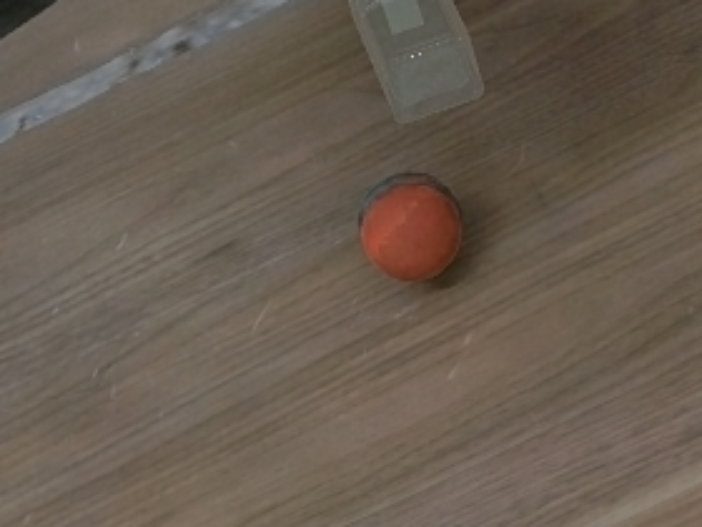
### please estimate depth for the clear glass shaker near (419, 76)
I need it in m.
1.175 meters

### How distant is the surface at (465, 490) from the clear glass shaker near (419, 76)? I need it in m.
0.182 meters

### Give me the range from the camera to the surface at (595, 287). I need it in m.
1.148 meters

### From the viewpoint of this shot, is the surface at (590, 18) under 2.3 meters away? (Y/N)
Y

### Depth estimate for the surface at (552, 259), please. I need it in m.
1.165 meters

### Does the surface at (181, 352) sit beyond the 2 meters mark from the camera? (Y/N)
N

